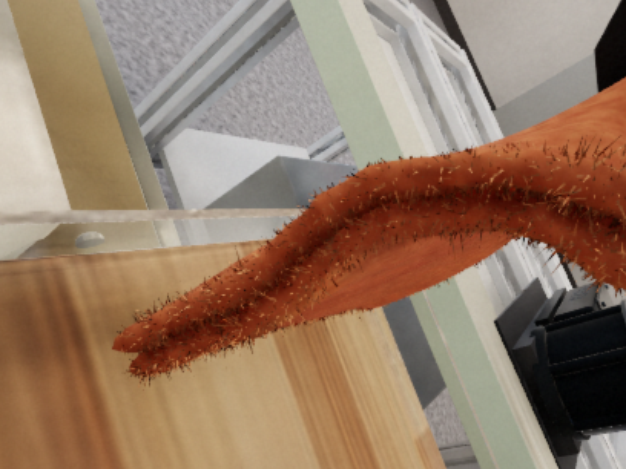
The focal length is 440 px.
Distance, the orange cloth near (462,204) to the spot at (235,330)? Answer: 41 mm
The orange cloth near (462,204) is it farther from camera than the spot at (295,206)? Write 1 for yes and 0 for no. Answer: 0
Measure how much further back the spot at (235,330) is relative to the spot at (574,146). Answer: 25 mm
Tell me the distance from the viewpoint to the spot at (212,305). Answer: 76 mm
